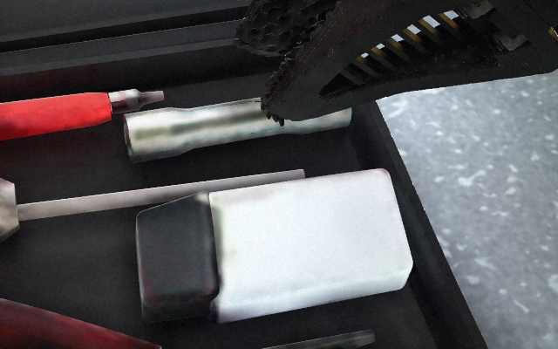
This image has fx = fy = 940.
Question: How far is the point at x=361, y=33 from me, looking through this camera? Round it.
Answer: 23cm

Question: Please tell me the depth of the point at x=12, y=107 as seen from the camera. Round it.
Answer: 28cm

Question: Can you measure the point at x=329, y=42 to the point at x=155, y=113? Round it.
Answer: 7cm

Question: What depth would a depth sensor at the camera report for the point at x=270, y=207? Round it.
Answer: 27cm

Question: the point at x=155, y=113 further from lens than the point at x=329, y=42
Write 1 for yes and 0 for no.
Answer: 1

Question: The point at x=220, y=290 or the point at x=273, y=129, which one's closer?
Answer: The point at x=220, y=290

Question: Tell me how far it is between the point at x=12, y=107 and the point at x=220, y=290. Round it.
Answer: 9cm

